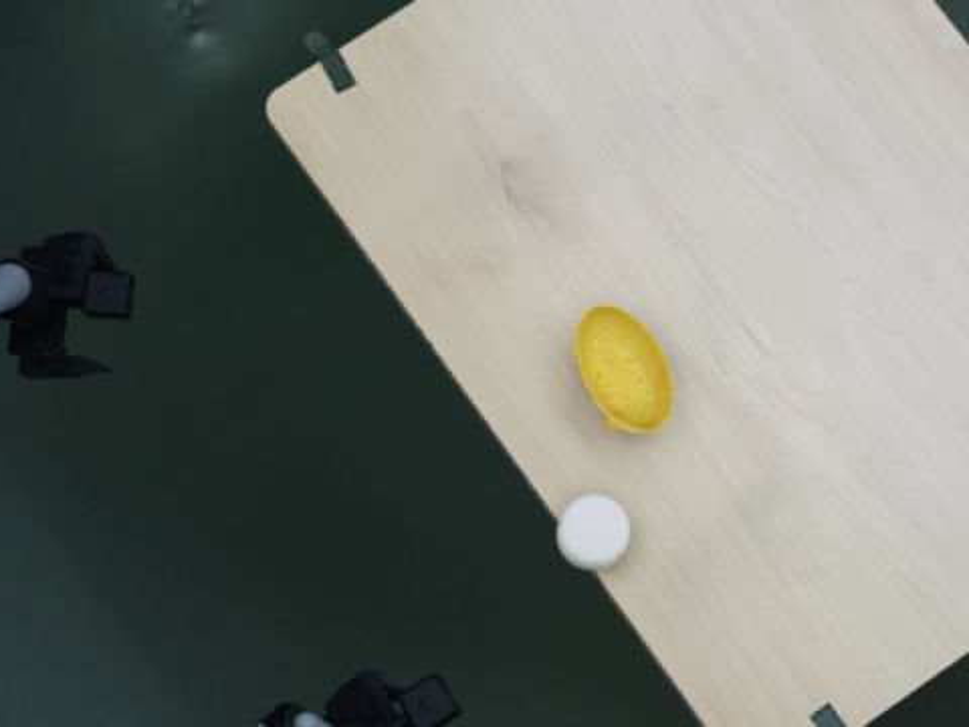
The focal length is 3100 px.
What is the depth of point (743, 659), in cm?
279.7
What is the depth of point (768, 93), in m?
2.947
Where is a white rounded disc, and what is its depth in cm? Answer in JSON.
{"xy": [608, 526], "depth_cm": 279.0}
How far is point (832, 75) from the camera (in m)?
2.953
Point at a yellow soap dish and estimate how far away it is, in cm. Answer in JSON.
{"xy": [614, 360], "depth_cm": 284.9}
